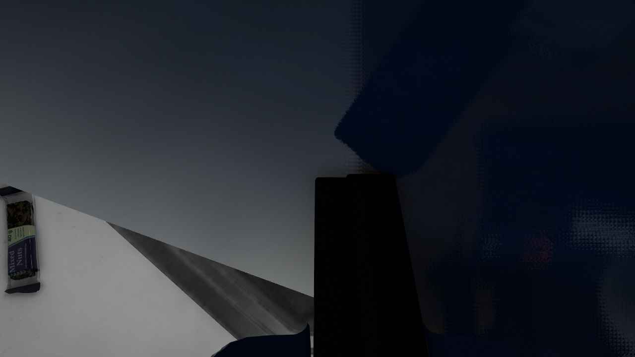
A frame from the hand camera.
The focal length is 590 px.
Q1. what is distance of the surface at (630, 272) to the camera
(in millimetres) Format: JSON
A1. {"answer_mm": 87}

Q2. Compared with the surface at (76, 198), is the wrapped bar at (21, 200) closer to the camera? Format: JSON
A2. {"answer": false}

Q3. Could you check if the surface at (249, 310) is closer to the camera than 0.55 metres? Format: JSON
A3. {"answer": false}

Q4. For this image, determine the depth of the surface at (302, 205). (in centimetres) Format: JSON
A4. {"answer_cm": 11.5}

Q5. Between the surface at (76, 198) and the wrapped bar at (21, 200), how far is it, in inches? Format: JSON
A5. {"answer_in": 27.8}

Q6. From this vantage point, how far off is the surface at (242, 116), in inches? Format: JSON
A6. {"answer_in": 3.4}

